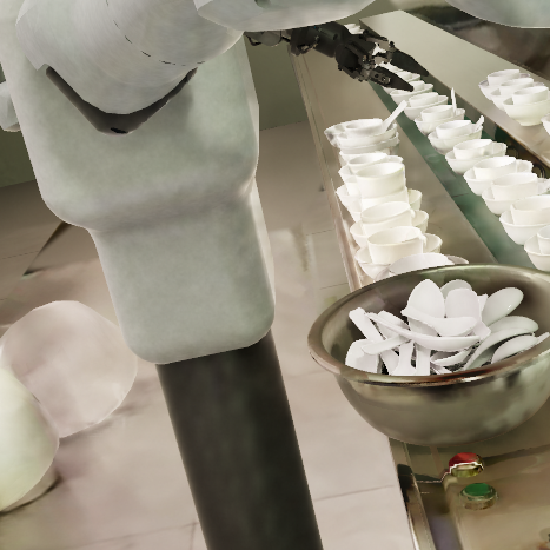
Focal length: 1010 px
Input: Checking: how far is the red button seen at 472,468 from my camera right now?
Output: Approx. 83.6 centimetres.
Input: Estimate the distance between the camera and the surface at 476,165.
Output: Approx. 170.1 centimetres.
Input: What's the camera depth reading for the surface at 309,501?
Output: Approx. 112.2 centimetres.
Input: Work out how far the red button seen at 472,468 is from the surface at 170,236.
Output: Approx. 34.0 centimetres.
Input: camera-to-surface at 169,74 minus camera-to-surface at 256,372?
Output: Approx. -40.2 centimetres.
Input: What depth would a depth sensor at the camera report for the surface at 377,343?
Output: Approx. 91.5 centimetres.
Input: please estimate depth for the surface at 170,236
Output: Approx. 92.7 centimetres.
